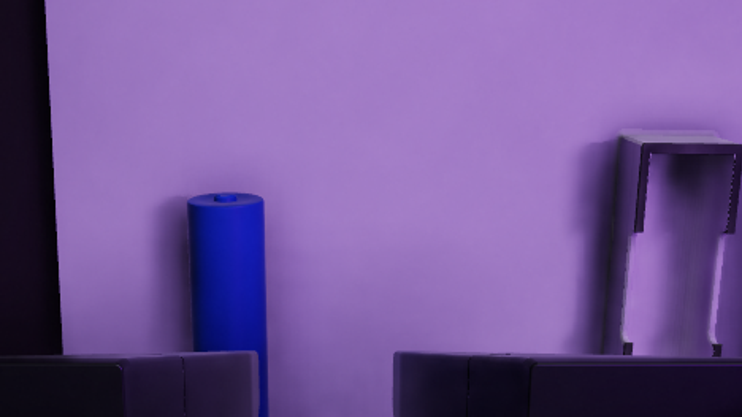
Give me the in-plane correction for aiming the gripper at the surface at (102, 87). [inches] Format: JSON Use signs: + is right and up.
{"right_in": -1.7, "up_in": 1.8}
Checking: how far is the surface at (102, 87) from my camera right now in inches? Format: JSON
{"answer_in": 7.0}
